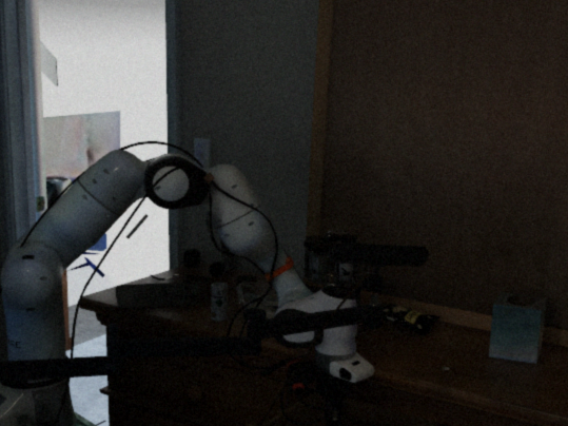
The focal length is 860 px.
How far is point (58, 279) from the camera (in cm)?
166.1
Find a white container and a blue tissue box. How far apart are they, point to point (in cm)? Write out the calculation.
White container: at (221, 296), depth ≈ 218.1 cm
Blue tissue box: at (512, 325), depth ≈ 199.2 cm
Difference in the image plane ≈ 70.8 cm
Depth difference = 218.1 - 199.2 = 18.9 cm
Total distance = √(difference in the image plane² + depth difference²) = √(70.8² + 18.9²) = 73.3 cm
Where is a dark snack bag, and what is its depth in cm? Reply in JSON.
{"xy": [418, 324], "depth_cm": 217.3}
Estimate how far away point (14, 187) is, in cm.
315.7
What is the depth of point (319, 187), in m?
2.404
